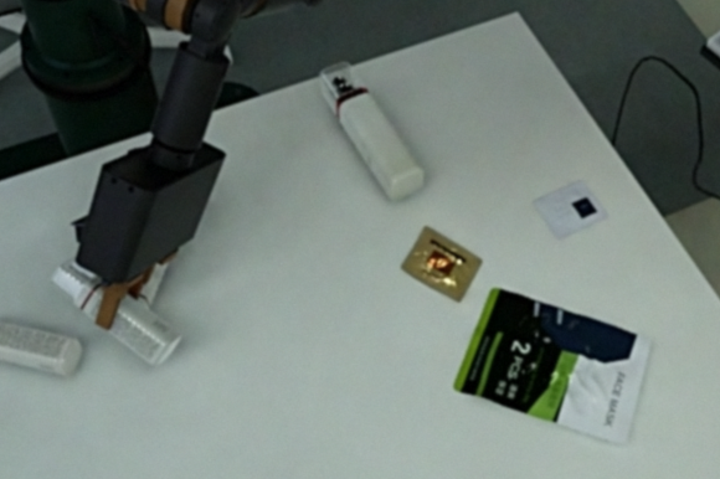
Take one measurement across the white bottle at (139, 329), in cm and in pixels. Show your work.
Actual size: about 5.8 cm
Edges: (116, 311), (170, 352)
Size in pixels = sqrt((170 - 116)^2 + (352 - 311)^2) = 68 px
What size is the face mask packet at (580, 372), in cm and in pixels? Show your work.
Actual size: about 16.4 cm
Edges: (472, 337), (639, 392)
Size in pixels = sqrt((639 - 472)^2 + (392 - 337)^2) = 176 px
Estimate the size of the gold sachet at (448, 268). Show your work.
Actual size: about 6.9 cm
Edges: (412, 247), (471, 282)
Size in pixels = sqrt((471 - 412)^2 + (282 - 247)^2) = 69 px
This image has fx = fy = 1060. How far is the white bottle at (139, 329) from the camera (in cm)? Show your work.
Distance from the camera = focal length * actual size / size in pixels = 1060 * 5.8 / 68 = 90.4 cm
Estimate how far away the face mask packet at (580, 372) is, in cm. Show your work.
Distance from the camera = focal length * actual size / size in pixels = 1060 * 16.4 / 176 = 98.8 cm
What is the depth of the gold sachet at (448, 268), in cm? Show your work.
Distance from the camera = focal length * actual size / size in pixels = 1060 * 6.9 / 69 = 106.0 cm
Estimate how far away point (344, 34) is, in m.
2.176
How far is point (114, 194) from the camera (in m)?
0.818
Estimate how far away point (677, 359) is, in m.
1.013
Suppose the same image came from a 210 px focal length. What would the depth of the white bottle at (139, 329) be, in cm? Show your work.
Distance from the camera = focal length * actual size / size in pixels = 210 * 5.8 / 68 = 17.9 cm
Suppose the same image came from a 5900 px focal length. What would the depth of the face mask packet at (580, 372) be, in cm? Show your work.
Distance from the camera = focal length * actual size / size in pixels = 5900 * 16.4 / 176 = 549.8 cm
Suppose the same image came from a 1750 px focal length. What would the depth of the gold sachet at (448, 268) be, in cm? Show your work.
Distance from the camera = focal length * actual size / size in pixels = 1750 * 6.9 / 69 = 175.0 cm
